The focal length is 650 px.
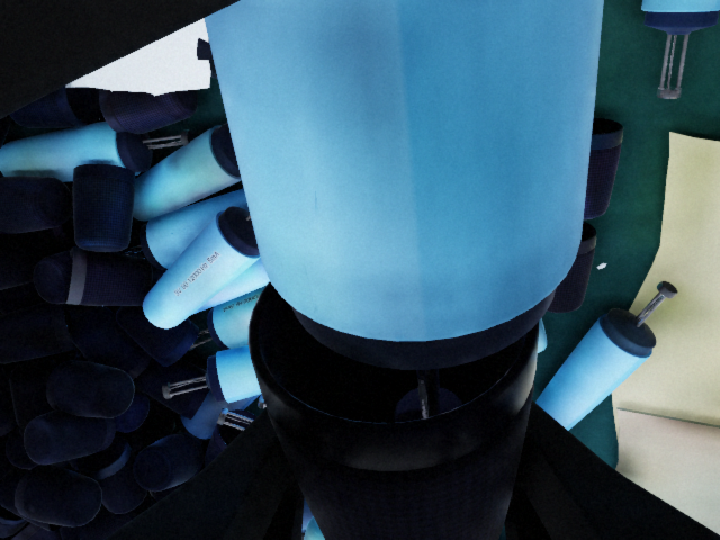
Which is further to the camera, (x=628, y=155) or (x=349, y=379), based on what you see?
(x=628, y=155)

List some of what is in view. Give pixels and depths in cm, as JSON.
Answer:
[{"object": "light blue cylinder", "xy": [240, 378], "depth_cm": 43.5}, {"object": "blue handle", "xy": [222, 260], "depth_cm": 38.0}, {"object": "dark cap", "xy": [105, 227], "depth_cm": 39.0}]

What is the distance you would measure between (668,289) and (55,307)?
38.1 centimetres

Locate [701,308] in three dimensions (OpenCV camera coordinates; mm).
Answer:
(206, 23, 396)

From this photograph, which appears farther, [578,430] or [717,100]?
[578,430]

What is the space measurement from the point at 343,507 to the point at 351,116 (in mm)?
54

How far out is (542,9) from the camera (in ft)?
0.147

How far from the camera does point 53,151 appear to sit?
40.2 cm

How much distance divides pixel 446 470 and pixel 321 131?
0.044 metres

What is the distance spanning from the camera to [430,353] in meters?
0.066

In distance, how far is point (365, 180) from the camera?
0.051 metres

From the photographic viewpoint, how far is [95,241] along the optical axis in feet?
1.276

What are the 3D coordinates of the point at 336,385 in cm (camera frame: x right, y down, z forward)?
(-0.4, 1.9, 10.9)

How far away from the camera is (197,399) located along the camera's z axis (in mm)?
469

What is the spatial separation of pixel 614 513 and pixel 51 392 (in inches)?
16.85

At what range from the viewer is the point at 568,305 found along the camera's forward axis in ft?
1.246

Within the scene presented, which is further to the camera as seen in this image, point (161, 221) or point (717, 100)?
point (161, 221)

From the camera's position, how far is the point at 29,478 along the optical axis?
43.7 centimetres
